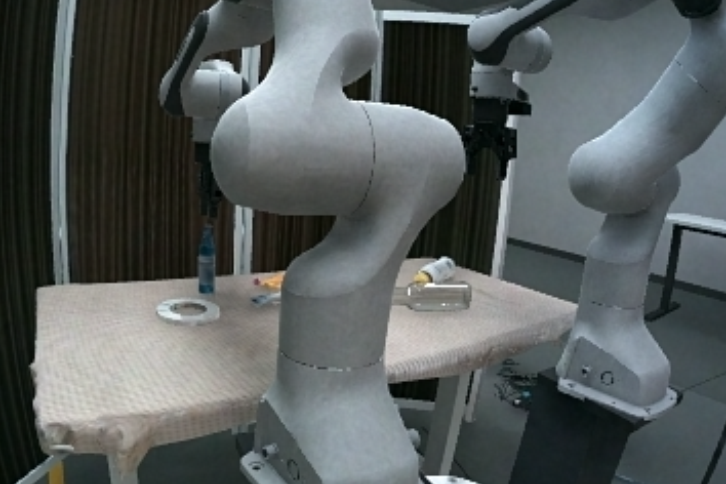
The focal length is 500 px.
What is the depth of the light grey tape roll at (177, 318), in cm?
98.4
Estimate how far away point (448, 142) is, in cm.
45.7
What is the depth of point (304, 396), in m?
0.447
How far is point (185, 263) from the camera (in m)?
1.494
